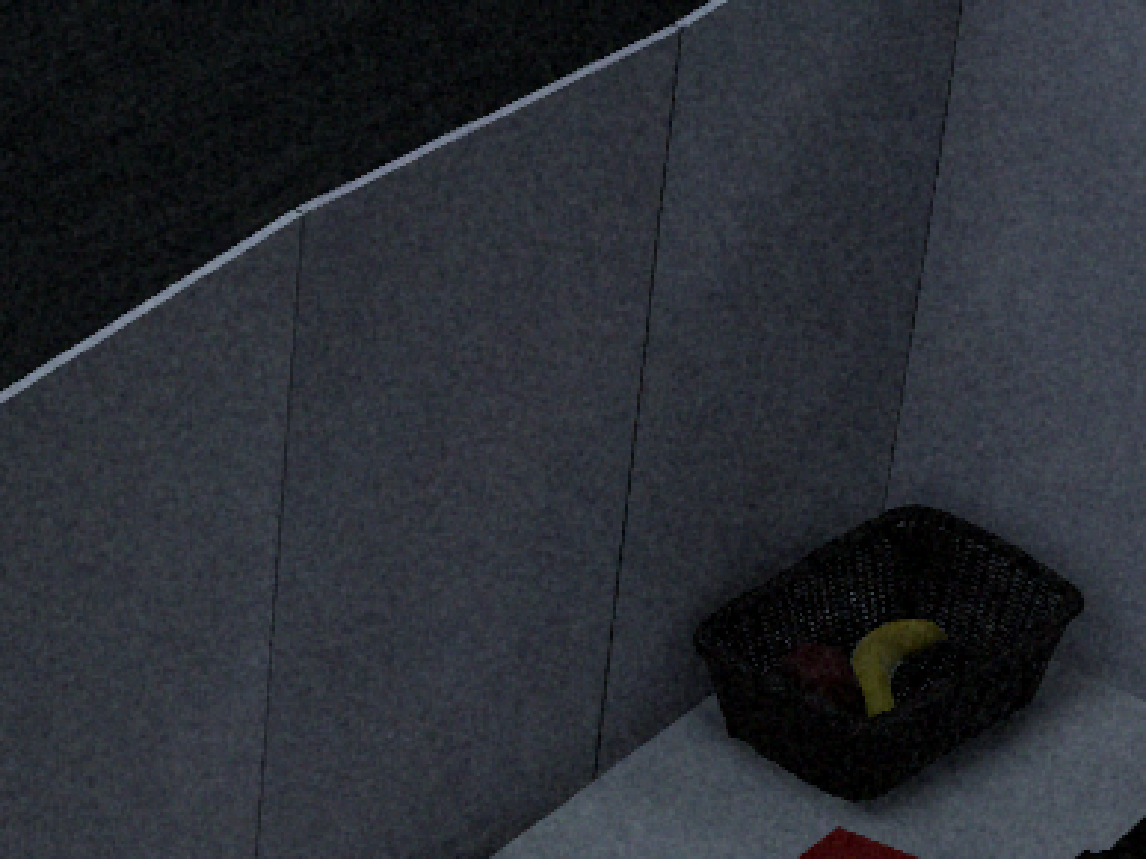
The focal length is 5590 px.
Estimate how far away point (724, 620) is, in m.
4.37
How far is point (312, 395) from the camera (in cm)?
380.8
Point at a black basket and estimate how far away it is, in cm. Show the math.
Location: (786, 715)
Endpoints: (831, 542), (954, 745)
Span in pixels = √((954 − 831)² + (745 − 542)²) = 237 px
True span ≈ 19.8 cm
Distance from the camera = focal length × true span ÷ span in pixels = 5590 × 19.8 ÷ 237 = 467.0 cm
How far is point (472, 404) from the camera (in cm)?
397.1
